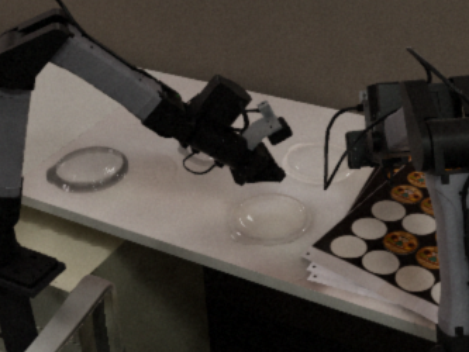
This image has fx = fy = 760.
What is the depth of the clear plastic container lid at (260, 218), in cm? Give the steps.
Physical size ≈ 15.3 cm
Edges: (228, 218), (310, 218)
Size in the image = 310 − 228 = 82 px
Depth = focal length × physical size ÷ size in the image = 760 × 15.3 ÷ 82 = 141.8 cm
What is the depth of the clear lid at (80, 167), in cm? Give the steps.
Physical size ≈ 15.9 cm
Edges: (51, 167), (127, 167)
Size in the image = 127 − 51 = 76 px
Depth = focal length × physical size ÷ size in the image = 760 × 15.9 ÷ 76 = 159.0 cm
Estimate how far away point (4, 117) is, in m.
1.165
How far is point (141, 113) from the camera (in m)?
1.208
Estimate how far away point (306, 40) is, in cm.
174.1
